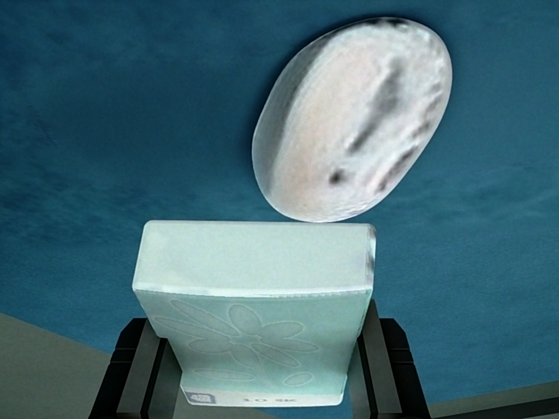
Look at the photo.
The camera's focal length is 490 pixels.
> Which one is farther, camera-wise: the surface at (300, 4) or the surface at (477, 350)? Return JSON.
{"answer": "surface at (477, 350)"}
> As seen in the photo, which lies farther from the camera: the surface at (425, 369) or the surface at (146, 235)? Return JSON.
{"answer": "surface at (425, 369)"}
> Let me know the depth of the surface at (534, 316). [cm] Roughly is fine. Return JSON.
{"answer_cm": 36}
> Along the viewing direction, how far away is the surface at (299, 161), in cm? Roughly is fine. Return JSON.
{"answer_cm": 18}
